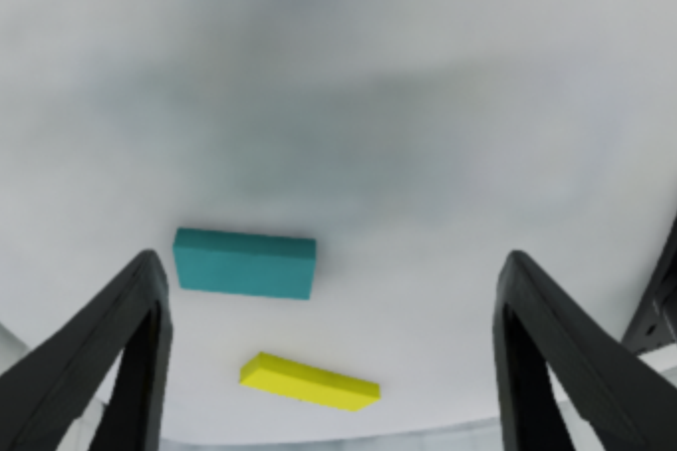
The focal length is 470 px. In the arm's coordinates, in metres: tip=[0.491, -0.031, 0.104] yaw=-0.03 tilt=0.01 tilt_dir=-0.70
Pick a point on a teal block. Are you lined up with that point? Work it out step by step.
Teal block: pixel (286, 273)
Spot straight below the gripper: (327, 107)
Offset right in the image ≈ -0.019 m
Offset up in the image ≈ -0.077 m
Image right, in the arm's axes = (cos(yaw), sin(yaw)) = (cos(-0.03), sin(-0.03)) = (1.000, -0.030)
Image up, in the arm's axes = (-sin(yaw), cos(yaw)) = (0.030, 1.000)
Move = offset right * image right + offset up * image up = -0.019 * (1.000, -0.030) + (-0.077) * (0.030, 1.000) = (-0.021, -0.076) m
New position = tip + move = (0.491, -0.031) + (-0.021, -0.076) = (0.470, -0.107) m
Distance to move = sqrt((-0.021)^2 + (-0.076)^2) = 0.079 m
Lined up (within 0.02 m)? 0.079 >= 0.02, so no
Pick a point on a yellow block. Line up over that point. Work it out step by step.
Yellow block: pixel (265, 376)
Spot straight below the gripper: (327, 107)
Offset right in the image ≈ -0.041 m
Offset up in the image ≈ -0.186 m
Image right, in the arm's axes = (cos(yaw), sin(yaw)) = (cos(-0.03), sin(-0.03)) = (1.000, -0.030)
Image up, in the arm's axes = (-sin(yaw), cos(yaw)) = (0.030, 1.000)
Move = offset right * image right + offset up * image up = -0.041 * (1.000, -0.030) + (-0.186) * (0.030, 1.000) = (-0.047, -0.185) m
New position = tip + move = (0.491, -0.031) + (-0.047, -0.185) = (0.444, -0.216) m
Distance to move = sqrt((-0.047)^2 + (-0.185)^2) = 0.191 m
Lined up before the move (within 0.02 m)? 0.191 >= 0.02, so no
